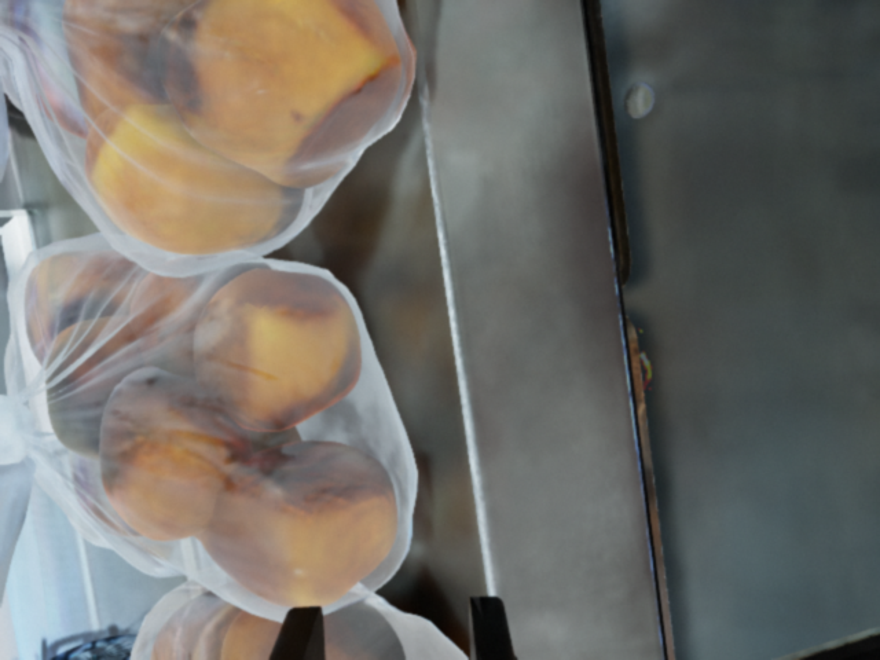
Robot hand: nearer to point (x=576, y=371) or to point (x=520, y=477)?
point (x=520, y=477)
What distance along the pointing axis separates the jaws from point (x=525, y=205) in millimetres?
around 85mm
How far sideways must you move the gripper to be aligned with point (x=525, y=205) in millimetres?
35mm right
In image space from the wrist cam, does the gripper go up or down toward point (x=525, y=205)?
up
